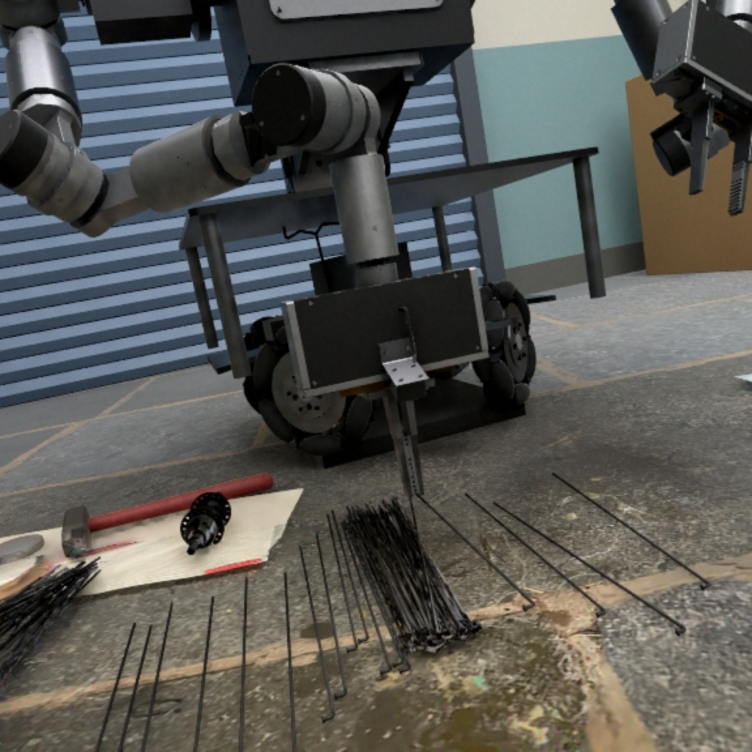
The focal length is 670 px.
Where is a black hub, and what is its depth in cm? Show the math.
Position in the image: (209, 520)
Edges: (187, 513), (223, 534)
Apparent size = sqrt((223 - 187)**2 + (534 - 513)**2) = 42 px
Real size ~ 4.0 cm
Depth = focal length * real size / apparent size = 670 * 4.0 / 42 = 63.8 cm
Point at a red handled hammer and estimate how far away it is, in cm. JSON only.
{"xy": [78, 535], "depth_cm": 69.3}
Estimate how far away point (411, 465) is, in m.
0.576
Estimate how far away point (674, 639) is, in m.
0.398
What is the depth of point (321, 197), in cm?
74.1
